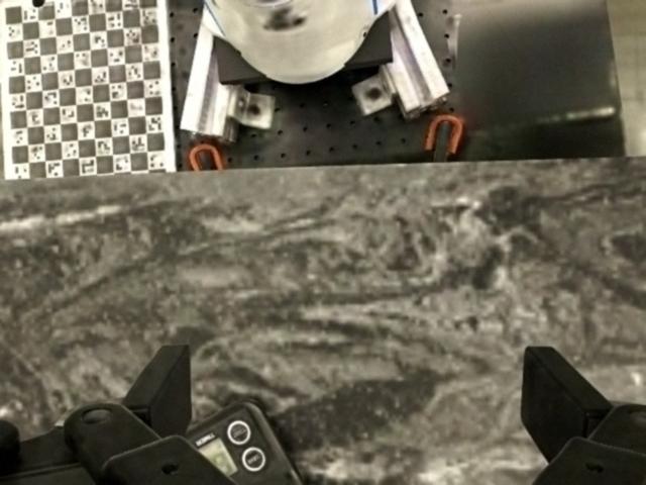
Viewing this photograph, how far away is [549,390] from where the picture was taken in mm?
132

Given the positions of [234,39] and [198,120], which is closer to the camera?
[234,39]

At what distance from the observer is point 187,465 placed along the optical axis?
8.2 cm

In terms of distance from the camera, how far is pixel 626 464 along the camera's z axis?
0.08m

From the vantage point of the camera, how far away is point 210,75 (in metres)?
0.60

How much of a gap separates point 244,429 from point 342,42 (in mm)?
346

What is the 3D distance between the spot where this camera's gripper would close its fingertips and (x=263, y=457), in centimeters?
24.7

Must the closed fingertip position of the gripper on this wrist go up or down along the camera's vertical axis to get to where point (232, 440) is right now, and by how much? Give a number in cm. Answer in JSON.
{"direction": "down", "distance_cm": 9.8}

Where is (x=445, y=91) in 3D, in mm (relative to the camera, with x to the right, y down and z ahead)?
(118, -145, 560)

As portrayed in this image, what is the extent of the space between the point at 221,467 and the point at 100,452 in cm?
31.6

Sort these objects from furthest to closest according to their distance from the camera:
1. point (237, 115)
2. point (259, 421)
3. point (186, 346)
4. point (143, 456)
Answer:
point (237, 115), point (259, 421), point (186, 346), point (143, 456)

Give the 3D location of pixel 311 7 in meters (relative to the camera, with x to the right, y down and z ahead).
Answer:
(-0.009, -0.182, 0.451)

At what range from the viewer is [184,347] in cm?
14.5

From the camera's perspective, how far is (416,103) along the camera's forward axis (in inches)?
22.15

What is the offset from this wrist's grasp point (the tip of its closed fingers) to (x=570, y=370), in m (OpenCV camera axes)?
(0.048, -0.004, -0.031)

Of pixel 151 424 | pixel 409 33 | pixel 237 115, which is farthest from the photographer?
pixel 237 115

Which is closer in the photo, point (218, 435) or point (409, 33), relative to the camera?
point (218, 435)

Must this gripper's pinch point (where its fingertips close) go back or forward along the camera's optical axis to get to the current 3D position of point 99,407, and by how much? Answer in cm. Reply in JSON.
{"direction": "back", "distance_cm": 5.7}

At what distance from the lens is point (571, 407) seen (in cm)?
12.0

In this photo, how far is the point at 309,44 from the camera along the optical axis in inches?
19.91

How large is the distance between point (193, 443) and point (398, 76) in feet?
1.24

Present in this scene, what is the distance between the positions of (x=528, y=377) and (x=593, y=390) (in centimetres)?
2.4

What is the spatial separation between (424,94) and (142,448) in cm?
53.5

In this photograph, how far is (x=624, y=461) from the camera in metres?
0.08

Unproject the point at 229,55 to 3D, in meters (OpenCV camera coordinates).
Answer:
(-0.092, -0.184, 0.572)

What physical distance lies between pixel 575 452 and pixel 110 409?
0.261 feet

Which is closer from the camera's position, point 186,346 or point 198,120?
point 186,346
